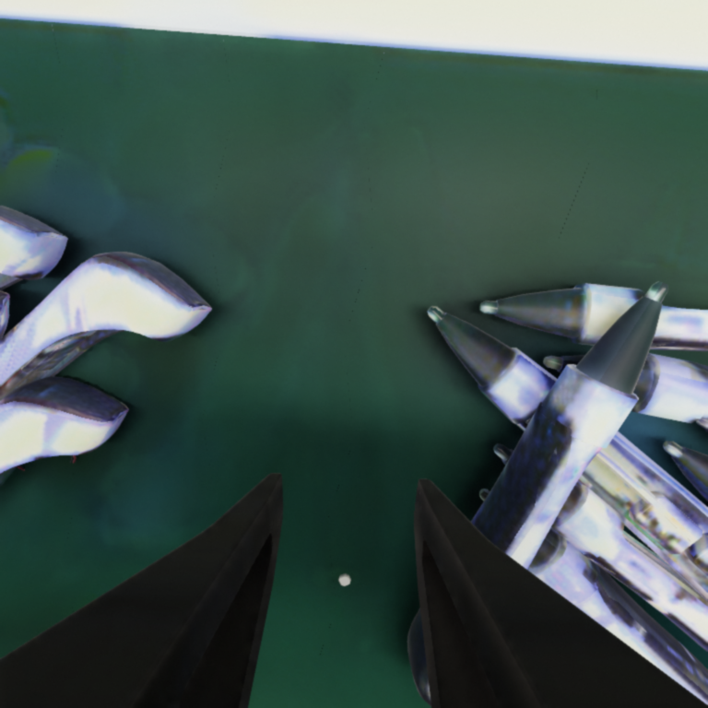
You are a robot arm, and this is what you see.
Query: I'd like the distance from the camera to the pen housing at (544, 479). Answer in centimetres. Tell me briefly.
Result: That's 13.8 cm.
Query: From this vantage point, how far off is the surface at (560, 415)? Answer in centimetres. Tell me briefly.
Result: I'd estimate 13.7 cm.
Query: Now determine: the surface at (505, 457) or the surface at (223, 675), which is farther from the camera? Tell me briefly.
Result: the surface at (505, 457)
Query: Would you say the surface at (619, 323) or the surface at (581, 579) is farther from the camera? Tell me briefly.
Result: The surface at (581, 579) lies farther out.
Query: Could you estimate how far the surface at (56, 447) is from the camera? Answer in centimetres. Tell me briefly.
Result: Maybe 16.6 cm.
Query: Depth estimate for the surface at (674, 643), please. Answer in centimetres. Tell me briefly.
Result: I'd estimate 17.0 cm.
